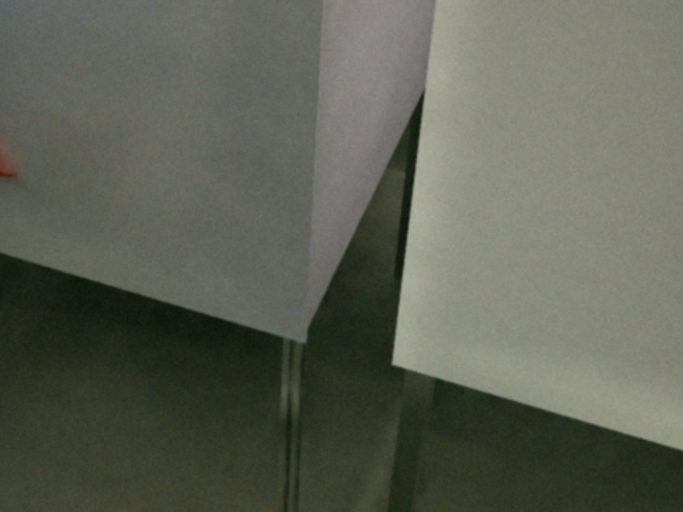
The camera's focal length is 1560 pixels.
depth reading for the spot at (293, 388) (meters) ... 2.43
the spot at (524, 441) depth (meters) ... 3.07
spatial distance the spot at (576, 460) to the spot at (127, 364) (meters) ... 0.91
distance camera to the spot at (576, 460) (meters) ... 3.05
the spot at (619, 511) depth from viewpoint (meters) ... 2.97
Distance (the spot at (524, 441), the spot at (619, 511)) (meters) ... 0.23
